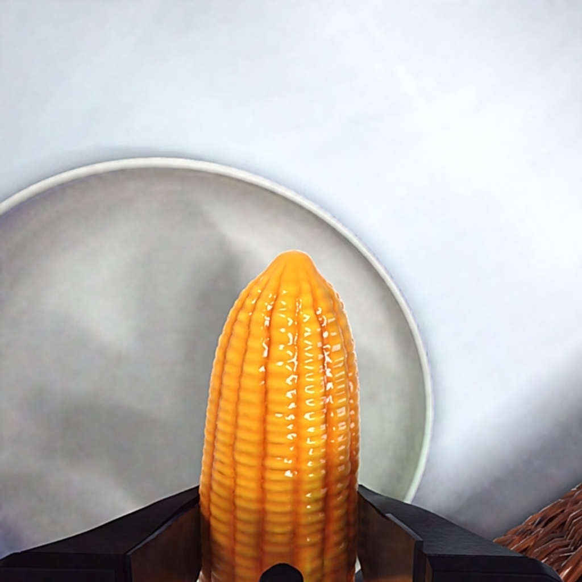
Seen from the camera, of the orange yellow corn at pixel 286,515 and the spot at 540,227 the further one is the spot at 540,227.
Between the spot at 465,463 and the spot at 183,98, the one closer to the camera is the spot at 183,98.
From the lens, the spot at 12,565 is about 11.0 cm away.
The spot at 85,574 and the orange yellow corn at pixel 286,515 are 5.4 cm apart.
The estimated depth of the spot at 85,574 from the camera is 11.0 cm.
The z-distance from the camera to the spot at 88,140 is 20.8 cm.
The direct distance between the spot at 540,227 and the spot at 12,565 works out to 20.4 cm.
